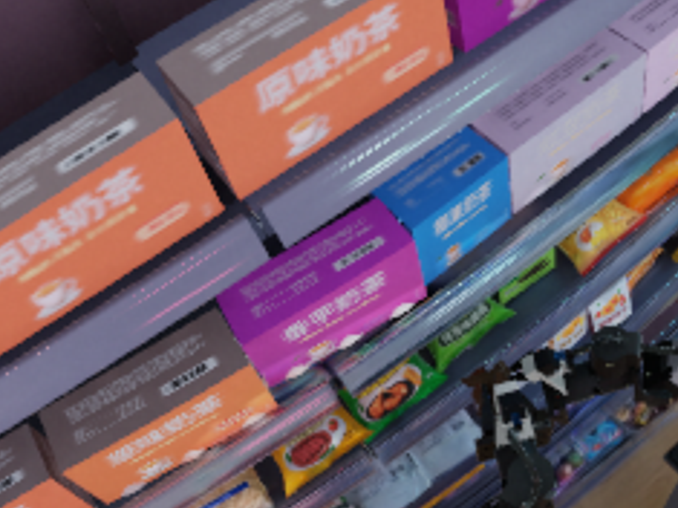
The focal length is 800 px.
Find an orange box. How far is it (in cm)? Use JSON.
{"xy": [203, 362], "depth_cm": 95.8}
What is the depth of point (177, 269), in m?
0.771
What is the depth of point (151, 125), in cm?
71.3
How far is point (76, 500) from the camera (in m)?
0.952
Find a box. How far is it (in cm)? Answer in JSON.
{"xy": [356, 44], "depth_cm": 77.5}
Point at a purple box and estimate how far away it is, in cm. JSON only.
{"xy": [356, 261], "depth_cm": 100.1}
